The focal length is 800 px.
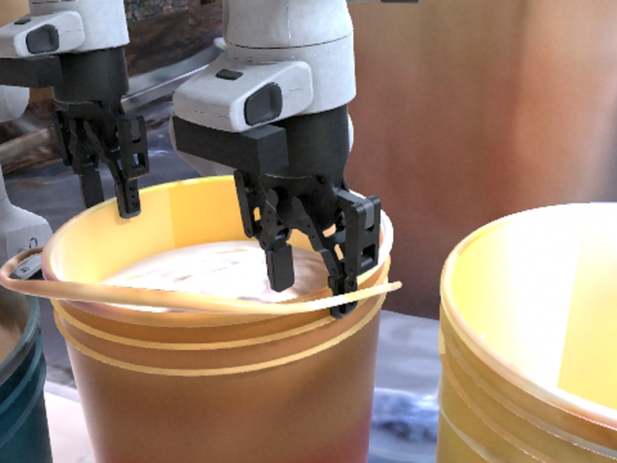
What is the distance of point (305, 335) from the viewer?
24.29 inches

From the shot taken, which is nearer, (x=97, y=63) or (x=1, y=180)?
(x=97, y=63)

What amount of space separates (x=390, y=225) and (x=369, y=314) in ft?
0.294

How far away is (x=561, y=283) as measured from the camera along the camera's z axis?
733 millimetres

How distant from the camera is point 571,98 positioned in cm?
112.9

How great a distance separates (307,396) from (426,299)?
694mm

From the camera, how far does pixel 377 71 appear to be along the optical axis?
1.231 m

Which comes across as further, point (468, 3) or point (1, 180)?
point (1, 180)

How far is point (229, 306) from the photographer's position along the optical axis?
20.96 inches

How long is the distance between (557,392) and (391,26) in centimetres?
82.6

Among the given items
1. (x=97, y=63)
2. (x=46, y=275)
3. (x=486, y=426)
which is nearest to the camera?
(x=486, y=426)

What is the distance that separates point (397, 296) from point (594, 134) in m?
0.411

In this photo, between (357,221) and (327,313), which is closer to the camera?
(357,221)

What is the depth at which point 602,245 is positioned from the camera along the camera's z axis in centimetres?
71.8

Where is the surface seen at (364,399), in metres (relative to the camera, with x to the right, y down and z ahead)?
(0.051, 0.152, 0.721)

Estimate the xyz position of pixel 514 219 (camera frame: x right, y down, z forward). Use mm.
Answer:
(178, -11, 685)

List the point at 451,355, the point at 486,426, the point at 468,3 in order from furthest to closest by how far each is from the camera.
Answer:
the point at 468,3 > the point at 451,355 > the point at 486,426

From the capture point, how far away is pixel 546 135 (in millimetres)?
1145

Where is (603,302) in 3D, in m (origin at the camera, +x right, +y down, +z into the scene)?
(0.276, 0.067, 0.742)

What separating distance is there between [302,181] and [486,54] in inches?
24.50

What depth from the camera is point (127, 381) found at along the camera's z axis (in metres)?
0.629

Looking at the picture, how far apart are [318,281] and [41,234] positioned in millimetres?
894

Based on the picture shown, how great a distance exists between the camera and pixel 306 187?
58.7 cm
